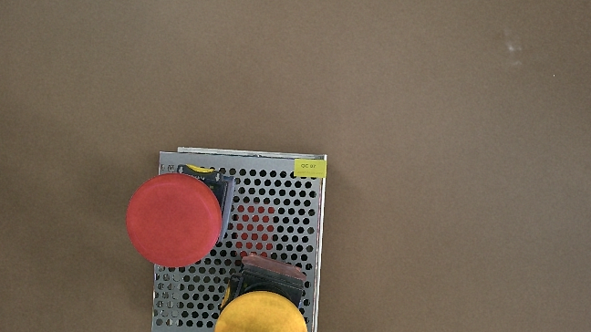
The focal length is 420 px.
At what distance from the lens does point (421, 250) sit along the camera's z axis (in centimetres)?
28.7

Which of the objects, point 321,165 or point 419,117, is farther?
point 419,117

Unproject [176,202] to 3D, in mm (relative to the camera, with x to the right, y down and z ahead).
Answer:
(-47, 15, 164)

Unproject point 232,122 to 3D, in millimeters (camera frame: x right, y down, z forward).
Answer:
(-43, -29, 282)

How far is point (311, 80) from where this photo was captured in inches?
11.13

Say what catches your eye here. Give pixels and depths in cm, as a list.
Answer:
- red button (181, 212): 16.4 cm

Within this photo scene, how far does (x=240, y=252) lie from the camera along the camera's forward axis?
0.799 feet

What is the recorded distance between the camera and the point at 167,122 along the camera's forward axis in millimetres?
280

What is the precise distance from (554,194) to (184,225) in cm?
25.4

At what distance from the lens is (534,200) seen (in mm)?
289

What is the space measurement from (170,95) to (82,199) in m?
0.09

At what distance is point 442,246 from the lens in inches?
11.33

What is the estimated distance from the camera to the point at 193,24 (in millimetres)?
279

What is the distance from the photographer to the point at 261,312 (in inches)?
6.50

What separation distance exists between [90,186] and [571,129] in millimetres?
329

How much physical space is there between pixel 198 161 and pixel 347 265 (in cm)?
12.5
